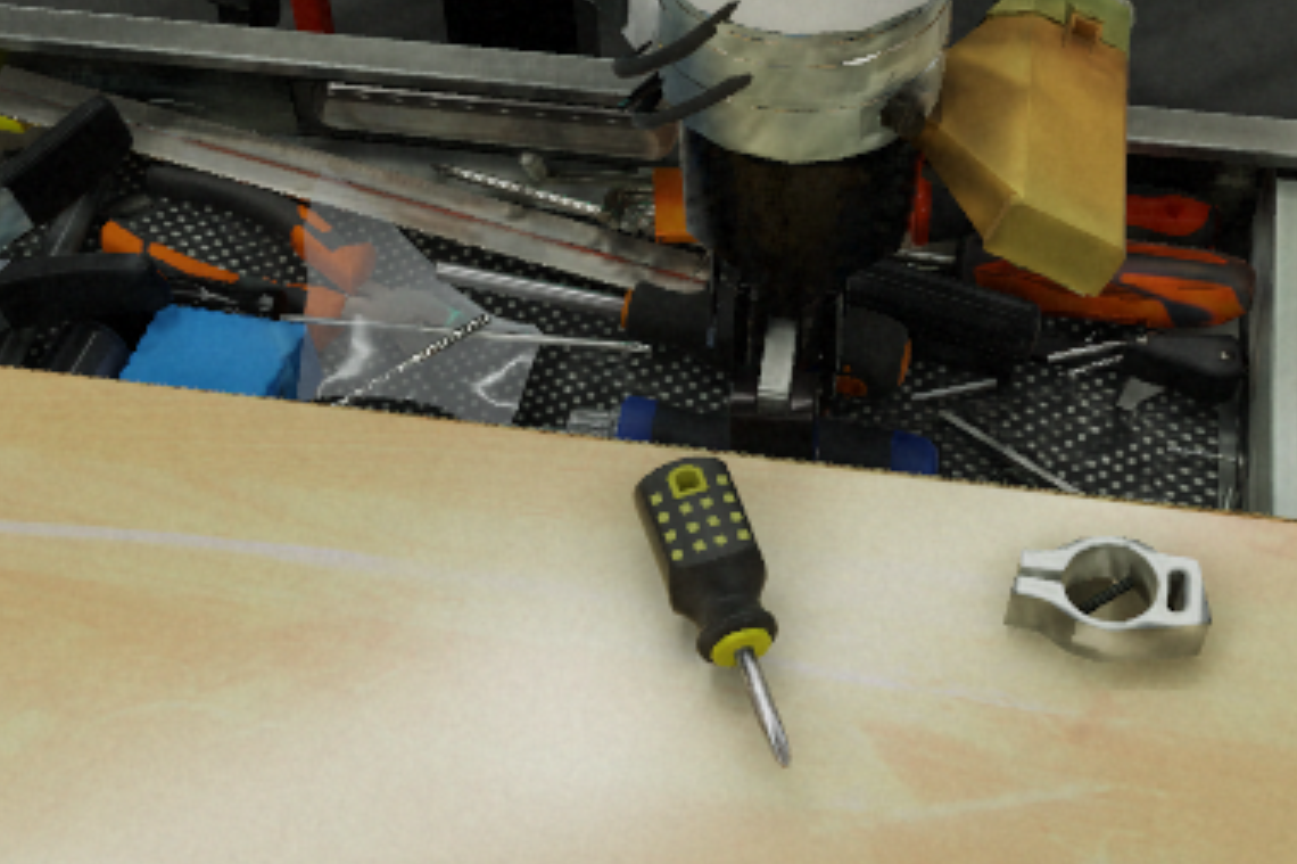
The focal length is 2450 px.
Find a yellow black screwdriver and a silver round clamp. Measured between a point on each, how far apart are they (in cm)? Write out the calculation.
Yellow black screwdriver: at (691, 500), depth ≈ 70.2 cm
Silver round clamp: at (1039, 572), depth ≈ 69.6 cm
Offset in the image plane ≈ 10.0 cm
Depth offset = 70.2 − 69.6 = 0.6 cm
Total distance = √(offset in the image plane² + depth offset²) = √(10.0² + 0.6²) = 10.0 cm
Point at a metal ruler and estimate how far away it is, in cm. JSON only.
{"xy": [418, 210], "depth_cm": 96.1}
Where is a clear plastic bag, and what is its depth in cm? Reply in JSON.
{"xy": [356, 254], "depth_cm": 92.7}
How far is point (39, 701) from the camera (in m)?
0.717
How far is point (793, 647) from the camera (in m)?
0.706
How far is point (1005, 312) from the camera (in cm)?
88.4
